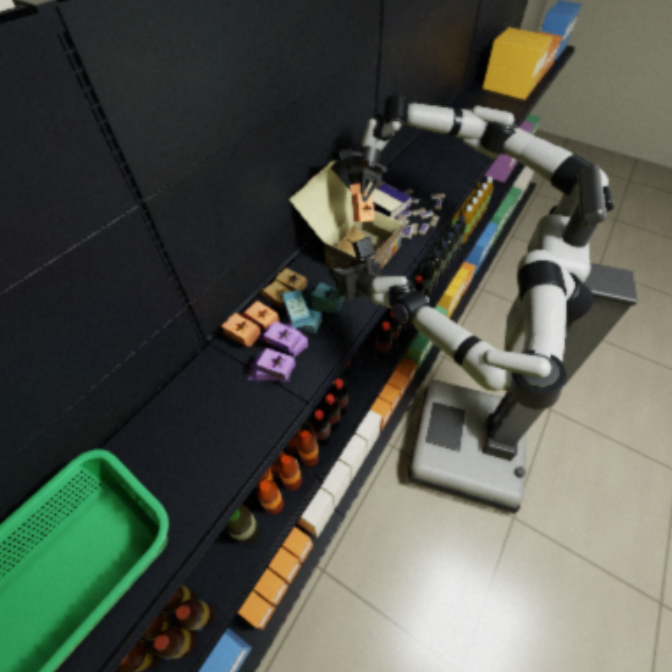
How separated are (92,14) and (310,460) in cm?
128.4

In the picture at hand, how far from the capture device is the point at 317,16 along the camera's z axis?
0.939 metres

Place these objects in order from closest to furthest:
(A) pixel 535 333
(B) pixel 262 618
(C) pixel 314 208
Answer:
(A) pixel 535 333
(C) pixel 314 208
(B) pixel 262 618

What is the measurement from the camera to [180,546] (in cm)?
87.0

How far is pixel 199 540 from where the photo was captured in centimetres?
87.5

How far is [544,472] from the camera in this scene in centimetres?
195.7

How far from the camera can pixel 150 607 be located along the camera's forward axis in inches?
32.20

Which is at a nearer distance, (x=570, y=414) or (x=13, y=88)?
(x=13, y=88)

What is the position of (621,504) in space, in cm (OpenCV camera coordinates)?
(128.9, 74.8, 186.6)

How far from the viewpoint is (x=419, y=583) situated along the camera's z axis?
1.731m

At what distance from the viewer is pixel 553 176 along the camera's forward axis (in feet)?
3.202

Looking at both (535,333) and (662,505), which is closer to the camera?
(535,333)

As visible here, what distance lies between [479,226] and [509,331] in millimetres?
1260

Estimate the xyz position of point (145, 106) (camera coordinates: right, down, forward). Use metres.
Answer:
(-0.320, -0.390, 0.705)

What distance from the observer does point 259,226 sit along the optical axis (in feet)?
3.675

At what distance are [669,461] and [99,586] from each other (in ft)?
7.647

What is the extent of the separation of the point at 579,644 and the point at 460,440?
32.53 inches
